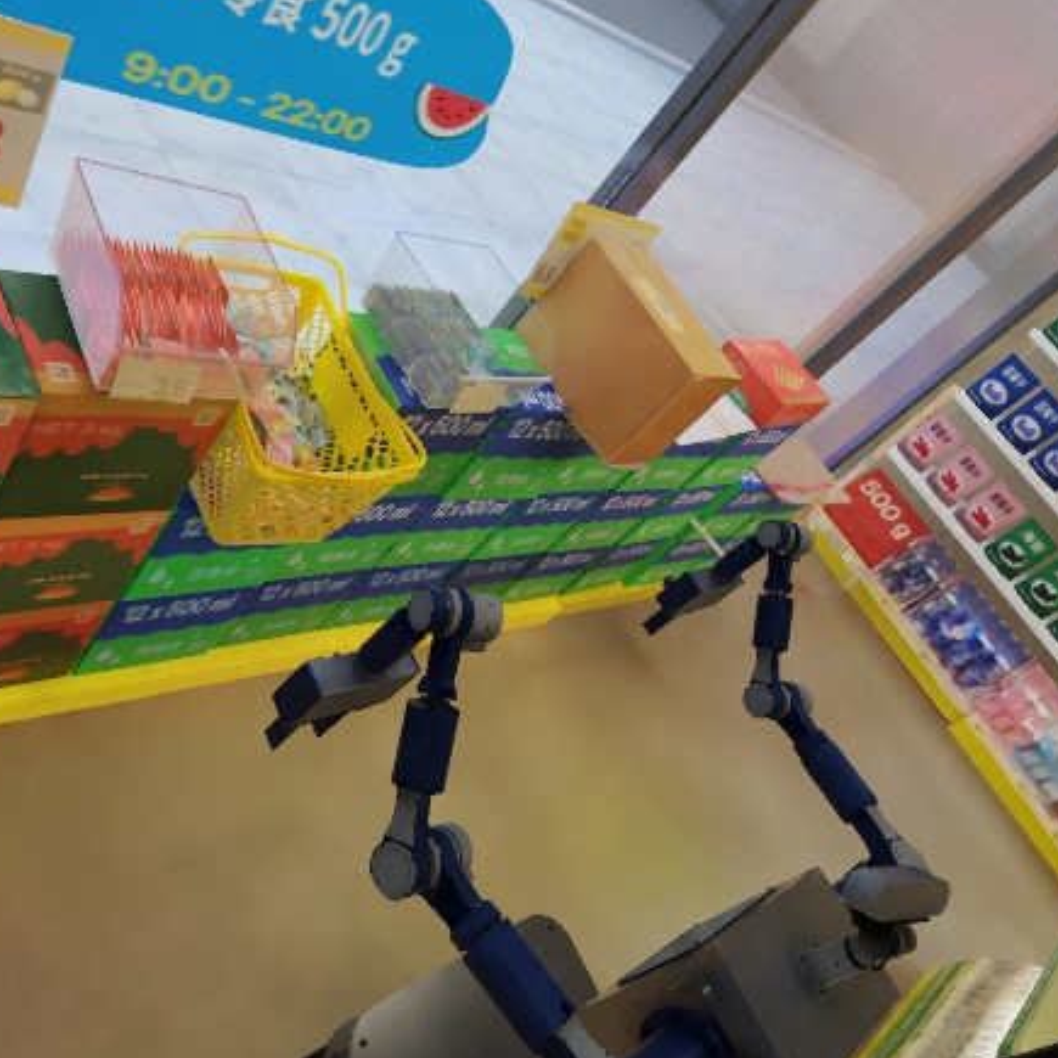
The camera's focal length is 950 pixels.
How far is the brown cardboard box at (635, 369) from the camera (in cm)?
186.7
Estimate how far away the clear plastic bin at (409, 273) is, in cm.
166.0
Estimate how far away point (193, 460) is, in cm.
141.5
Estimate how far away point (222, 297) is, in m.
1.39
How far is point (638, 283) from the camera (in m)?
1.79
